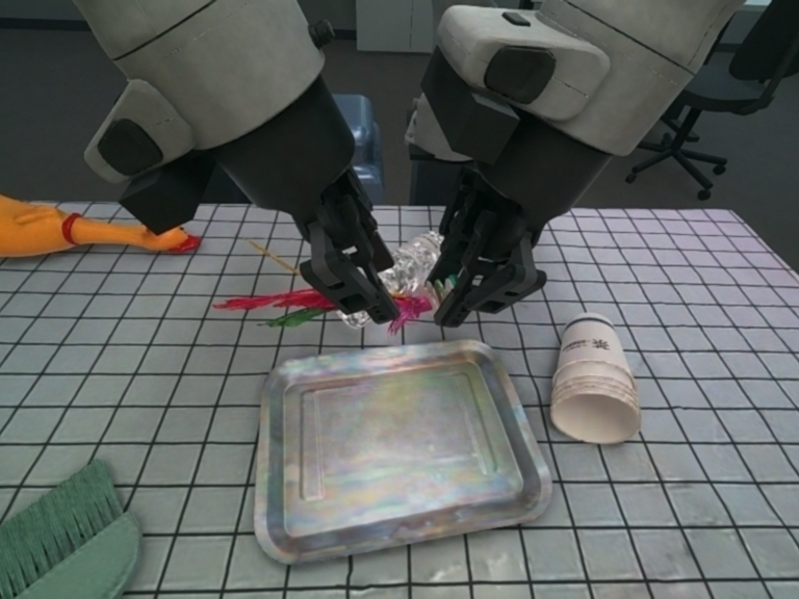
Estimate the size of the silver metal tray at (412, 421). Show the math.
True size ≈ 25.6 cm
Opposite edges: (256, 468), (527, 418)
Size in pixels = √((527 - 256)² + (468 - 418)²) = 276 px
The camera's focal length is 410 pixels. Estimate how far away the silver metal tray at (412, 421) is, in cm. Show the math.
Depth = focal length · true size / size in pixels = 410 · 25.6 / 276 = 38.0 cm
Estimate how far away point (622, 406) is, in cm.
39.7
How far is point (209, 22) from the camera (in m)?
0.160
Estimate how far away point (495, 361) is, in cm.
44.4
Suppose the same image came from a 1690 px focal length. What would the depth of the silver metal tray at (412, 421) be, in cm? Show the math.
Depth = focal length · true size / size in pixels = 1690 · 25.6 / 276 = 156.8 cm
